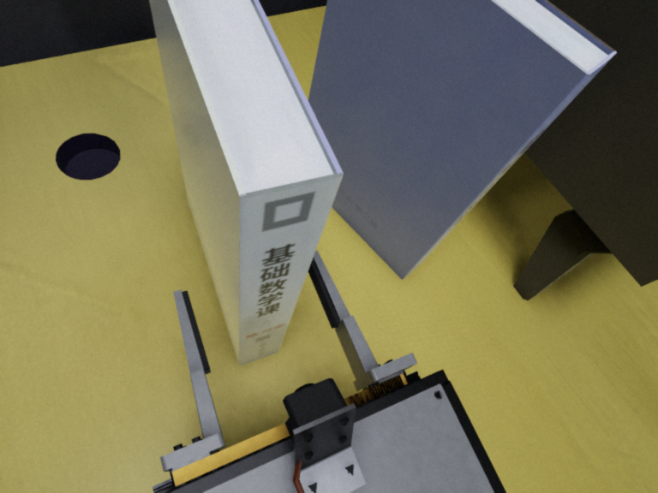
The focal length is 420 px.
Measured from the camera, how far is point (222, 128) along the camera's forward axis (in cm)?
13.8

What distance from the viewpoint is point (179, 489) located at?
0.174 meters

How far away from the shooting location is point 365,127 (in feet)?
1.054

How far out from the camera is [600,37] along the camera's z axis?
270 millimetres

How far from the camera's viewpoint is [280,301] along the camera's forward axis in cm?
22.8

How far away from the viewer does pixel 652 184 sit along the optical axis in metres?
0.277

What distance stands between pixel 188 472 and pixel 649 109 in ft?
1.086

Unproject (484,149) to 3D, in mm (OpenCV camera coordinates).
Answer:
(94, -59, 253)

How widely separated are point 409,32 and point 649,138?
17.0 cm

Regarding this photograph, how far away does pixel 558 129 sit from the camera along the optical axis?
12.52 inches

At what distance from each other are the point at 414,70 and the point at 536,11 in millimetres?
71

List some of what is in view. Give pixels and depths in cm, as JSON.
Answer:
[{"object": "white book", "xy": [260, 141], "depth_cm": 13.8}]

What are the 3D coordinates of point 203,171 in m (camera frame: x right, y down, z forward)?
(-0.060, -0.036, 0.200)

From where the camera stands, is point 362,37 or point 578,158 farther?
point 578,158

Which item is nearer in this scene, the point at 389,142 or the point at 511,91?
the point at 511,91

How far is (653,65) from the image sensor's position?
0.826 feet

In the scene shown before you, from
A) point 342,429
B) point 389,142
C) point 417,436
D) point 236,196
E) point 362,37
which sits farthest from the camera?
point 389,142

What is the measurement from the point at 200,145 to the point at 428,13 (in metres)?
0.148
